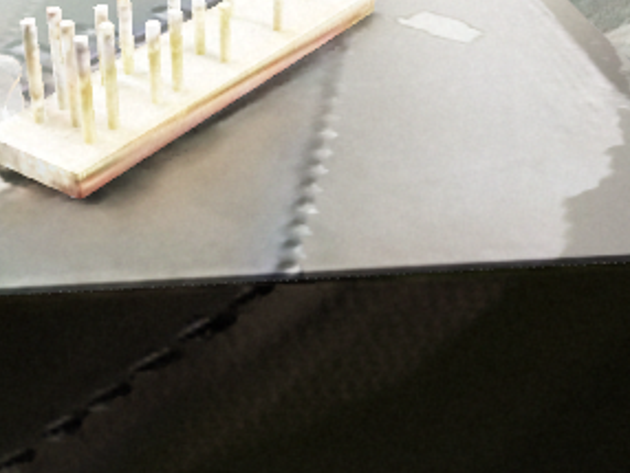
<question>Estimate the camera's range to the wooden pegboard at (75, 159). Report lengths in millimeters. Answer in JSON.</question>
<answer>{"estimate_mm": 394}</answer>
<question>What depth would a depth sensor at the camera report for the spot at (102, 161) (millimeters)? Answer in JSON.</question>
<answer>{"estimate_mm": 396}</answer>
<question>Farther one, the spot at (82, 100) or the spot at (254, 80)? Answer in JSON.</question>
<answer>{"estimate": "spot at (254, 80)"}</answer>
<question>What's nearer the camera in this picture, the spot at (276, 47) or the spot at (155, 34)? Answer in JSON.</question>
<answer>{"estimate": "spot at (155, 34)"}</answer>
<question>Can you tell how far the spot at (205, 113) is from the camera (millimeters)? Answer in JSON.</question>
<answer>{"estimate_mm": 444}</answer>
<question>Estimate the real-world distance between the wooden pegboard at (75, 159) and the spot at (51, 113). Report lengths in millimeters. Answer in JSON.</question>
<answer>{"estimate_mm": 40}</answer>
